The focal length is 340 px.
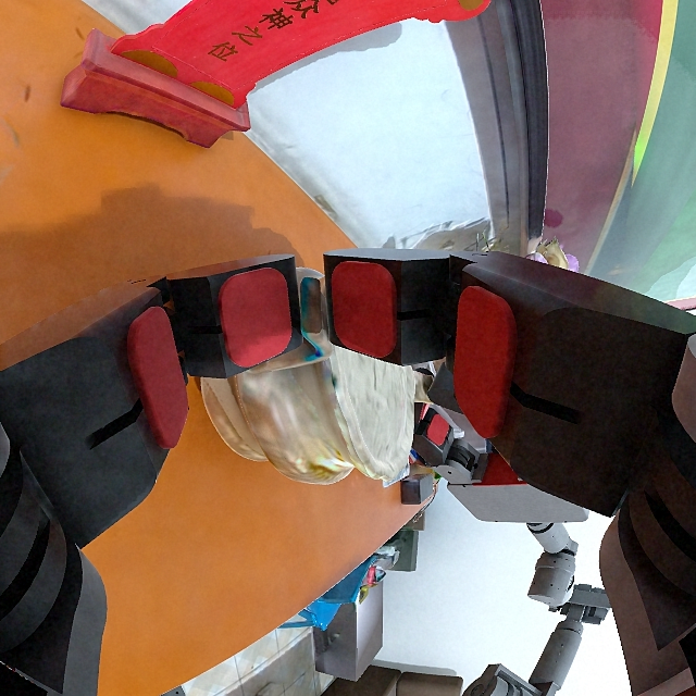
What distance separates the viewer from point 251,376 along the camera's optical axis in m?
0.185

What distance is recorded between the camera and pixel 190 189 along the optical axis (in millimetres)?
276

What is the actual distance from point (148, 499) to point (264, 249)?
0.948ft

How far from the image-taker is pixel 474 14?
0.164 m

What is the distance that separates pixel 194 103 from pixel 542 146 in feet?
1.248

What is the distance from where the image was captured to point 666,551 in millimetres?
26

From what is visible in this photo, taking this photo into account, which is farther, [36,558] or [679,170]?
[679,170]

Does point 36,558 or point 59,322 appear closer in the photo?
point 36,558

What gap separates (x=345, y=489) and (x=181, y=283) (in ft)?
1.410

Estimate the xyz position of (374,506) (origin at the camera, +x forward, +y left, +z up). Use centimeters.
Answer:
(55.3, -4.6, -27.6)

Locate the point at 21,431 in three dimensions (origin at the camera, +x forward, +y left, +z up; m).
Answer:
(0.039, 0.057, -0.015)

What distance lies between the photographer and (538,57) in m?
0.202

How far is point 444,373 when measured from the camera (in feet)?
1.038

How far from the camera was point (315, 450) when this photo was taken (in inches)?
7.96

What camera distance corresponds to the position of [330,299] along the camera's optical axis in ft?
0.451

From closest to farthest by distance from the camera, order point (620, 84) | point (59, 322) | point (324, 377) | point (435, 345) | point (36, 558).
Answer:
point (36, 558) → point (59, 322) → point (435, 345) → point (324, 377) → point (620, 84)

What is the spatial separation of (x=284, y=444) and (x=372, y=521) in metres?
0.430
